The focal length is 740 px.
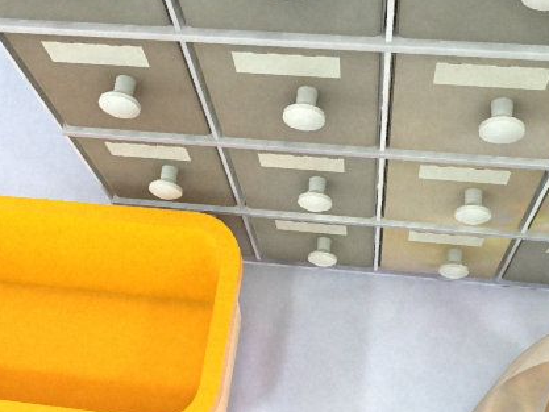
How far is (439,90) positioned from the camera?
0.283m

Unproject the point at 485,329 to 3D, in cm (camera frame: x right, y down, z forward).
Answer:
(13.1, 7.7, 45.3)

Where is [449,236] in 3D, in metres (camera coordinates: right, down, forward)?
(0.098, 0.017, 0.408)

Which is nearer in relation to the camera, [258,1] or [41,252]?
[258,1]

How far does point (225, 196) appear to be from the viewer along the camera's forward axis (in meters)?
0.402

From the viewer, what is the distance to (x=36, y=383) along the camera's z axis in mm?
464

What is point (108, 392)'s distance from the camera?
457mm

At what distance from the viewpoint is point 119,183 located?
1.331 ft

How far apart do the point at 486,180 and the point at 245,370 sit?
20.0cm

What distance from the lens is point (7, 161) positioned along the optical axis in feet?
1.778

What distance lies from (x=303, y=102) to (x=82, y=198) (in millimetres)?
277

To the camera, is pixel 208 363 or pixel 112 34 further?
pixel 208 363

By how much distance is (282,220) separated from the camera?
1.381ft

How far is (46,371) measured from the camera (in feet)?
1.532

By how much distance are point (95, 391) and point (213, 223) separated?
153mm

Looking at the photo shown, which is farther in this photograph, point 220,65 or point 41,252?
point 41,252

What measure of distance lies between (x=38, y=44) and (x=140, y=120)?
60mm

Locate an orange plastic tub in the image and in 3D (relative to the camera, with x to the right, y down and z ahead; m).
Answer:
(158,316), at (-0.075, 0.071, 0.475)
